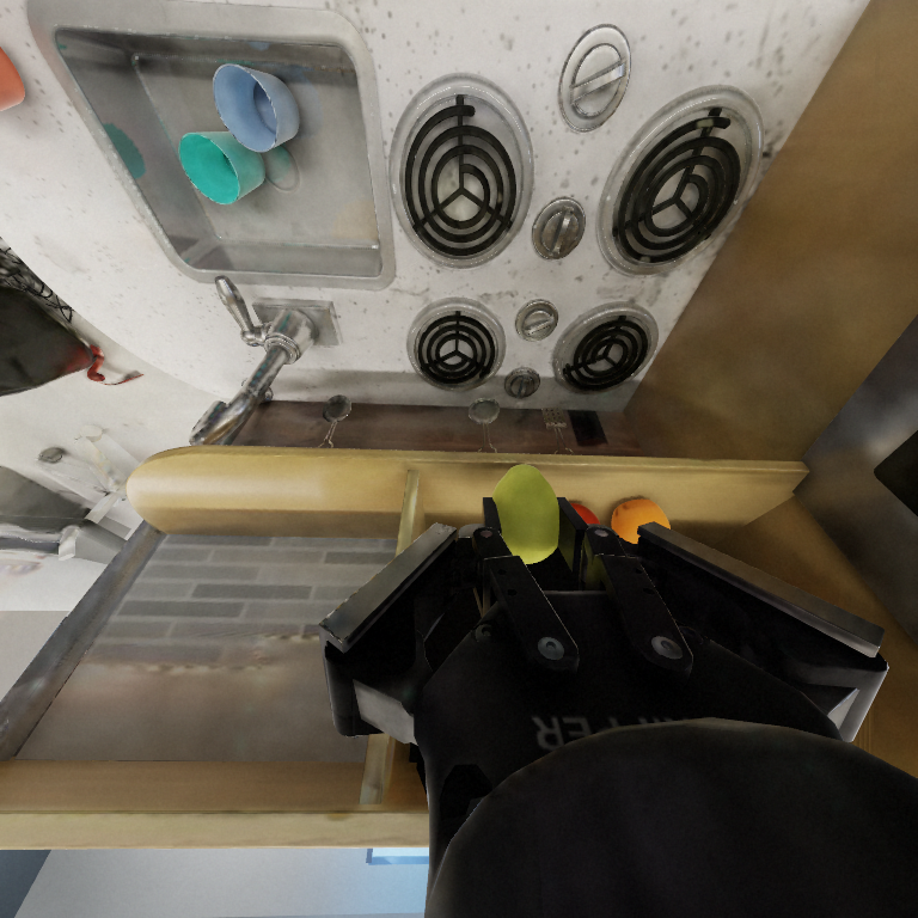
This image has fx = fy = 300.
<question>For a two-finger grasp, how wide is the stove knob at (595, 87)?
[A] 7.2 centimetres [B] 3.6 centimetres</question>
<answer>[B]</answer>
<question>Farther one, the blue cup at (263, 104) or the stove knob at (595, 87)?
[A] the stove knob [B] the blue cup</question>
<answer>[B]</answer>
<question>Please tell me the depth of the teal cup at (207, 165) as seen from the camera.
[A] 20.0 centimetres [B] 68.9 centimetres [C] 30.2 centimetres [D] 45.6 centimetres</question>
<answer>[C]</answer>
